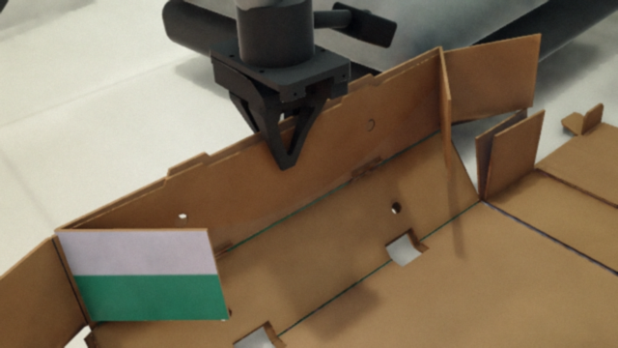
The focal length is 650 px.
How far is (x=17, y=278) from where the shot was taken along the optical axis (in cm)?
42.3

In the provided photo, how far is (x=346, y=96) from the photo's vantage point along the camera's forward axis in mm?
564

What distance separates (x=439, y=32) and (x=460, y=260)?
0.745 ft

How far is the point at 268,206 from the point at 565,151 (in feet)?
1.223

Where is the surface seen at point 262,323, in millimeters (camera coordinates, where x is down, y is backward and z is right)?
(125, -549, -39)

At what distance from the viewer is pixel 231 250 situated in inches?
21.59

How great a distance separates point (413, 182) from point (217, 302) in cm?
26.2

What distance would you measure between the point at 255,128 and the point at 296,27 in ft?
0.309

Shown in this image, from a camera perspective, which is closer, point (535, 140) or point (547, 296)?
point (547, 296)

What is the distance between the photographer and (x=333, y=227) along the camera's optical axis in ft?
1.954

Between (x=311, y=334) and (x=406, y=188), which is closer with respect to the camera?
(x=311, y=334)

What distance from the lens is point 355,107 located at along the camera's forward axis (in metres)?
0.577

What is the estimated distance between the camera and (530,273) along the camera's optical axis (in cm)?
58.7

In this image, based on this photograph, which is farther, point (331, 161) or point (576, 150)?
point (576, 150)

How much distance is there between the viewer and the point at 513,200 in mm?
674

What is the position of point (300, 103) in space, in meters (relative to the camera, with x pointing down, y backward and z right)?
(-0.055, -0.513, -0.006)

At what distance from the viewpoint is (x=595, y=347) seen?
20.27 inches
